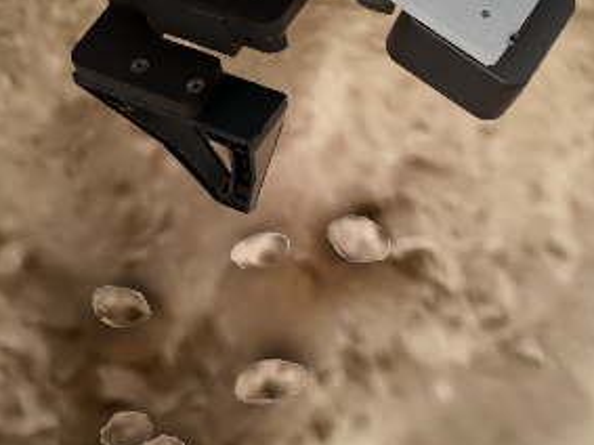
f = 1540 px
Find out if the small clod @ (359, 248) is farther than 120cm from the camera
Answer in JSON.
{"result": false}
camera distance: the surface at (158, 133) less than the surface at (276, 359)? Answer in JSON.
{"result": true}
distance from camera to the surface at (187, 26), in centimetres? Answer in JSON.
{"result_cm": 45.8}
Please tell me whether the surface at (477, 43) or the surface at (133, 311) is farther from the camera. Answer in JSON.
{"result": "surface at (133, 311)"}
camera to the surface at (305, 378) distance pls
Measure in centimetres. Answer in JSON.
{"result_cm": 58.6}
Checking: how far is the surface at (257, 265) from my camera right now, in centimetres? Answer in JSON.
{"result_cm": 60.0}
